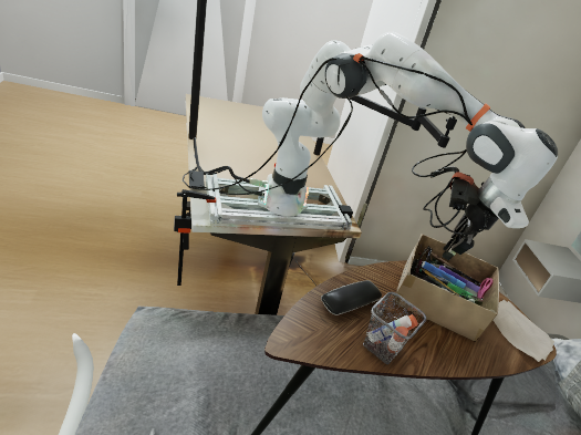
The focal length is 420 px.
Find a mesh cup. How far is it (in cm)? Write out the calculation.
Location: (382, 350)
Opposite edges: (369, 350), (409, 302)
Size in the image = √((409 - 369)² + (350 - 302)²) = 62 px
Physical size ≈ 13.6 cm
Depth = focal length × physical size / size in the image = 420 × 13.6 / 62 = 92.1 cm
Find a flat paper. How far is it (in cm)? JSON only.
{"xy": [525, 330], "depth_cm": 112.2}
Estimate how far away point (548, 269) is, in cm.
211.5
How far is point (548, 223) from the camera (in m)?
2.586
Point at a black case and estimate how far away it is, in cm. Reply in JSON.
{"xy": [348, 296], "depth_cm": 96.6}
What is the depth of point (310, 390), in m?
1.315
